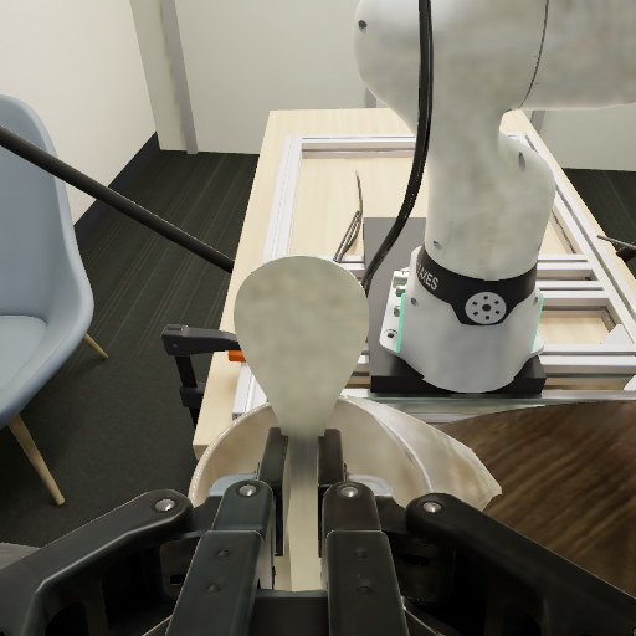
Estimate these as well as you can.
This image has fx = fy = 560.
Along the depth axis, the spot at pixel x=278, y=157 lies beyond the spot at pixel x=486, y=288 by 66 cm.
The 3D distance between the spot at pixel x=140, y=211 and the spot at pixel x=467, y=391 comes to 52 cm.
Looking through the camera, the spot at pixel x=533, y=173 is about 47 cm away.
